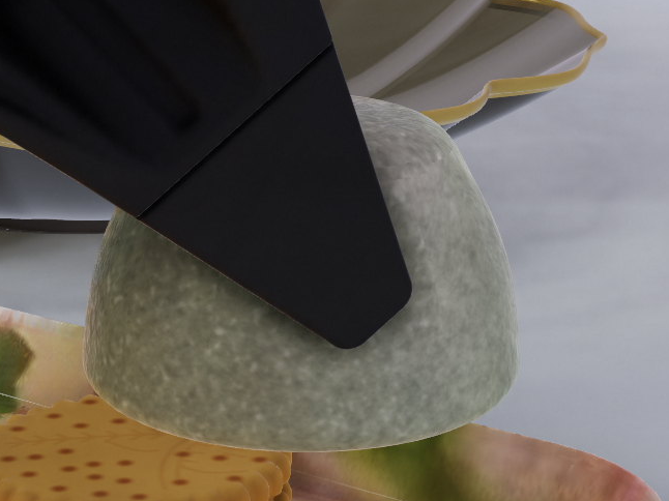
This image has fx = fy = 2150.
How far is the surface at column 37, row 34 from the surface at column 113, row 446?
About 122 mm.
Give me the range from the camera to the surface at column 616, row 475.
Somewhere near 318 mm.
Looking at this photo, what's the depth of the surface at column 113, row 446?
Somewhere near 332 mm.
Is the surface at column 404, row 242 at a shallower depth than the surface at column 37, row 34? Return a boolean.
false
